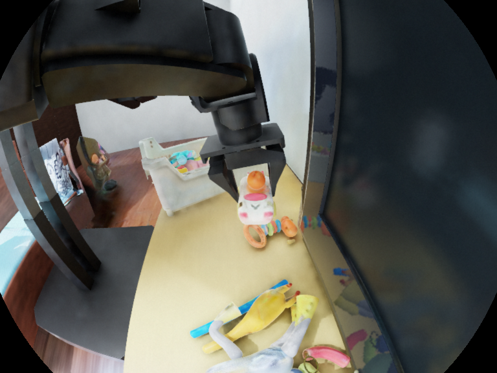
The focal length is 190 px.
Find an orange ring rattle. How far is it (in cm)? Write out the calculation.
Position in the image: (276, 226)
Endpoints: (245, 237), (296, 226)
Span in pixels = √((296 - 245)² + (237 - 226)²) = 52 px
Real span ≈ 10.8 cm
Depth = focal length × real span / span in pixels = 190 × 10.8 / 52 = 39.5 cm
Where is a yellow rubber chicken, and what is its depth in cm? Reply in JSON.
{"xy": [273, 307], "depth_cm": 21.9}
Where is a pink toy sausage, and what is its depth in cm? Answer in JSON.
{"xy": [322, 353], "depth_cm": 16.3}
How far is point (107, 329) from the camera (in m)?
0.336
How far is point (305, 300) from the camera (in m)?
0.204
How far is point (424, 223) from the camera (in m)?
0.084
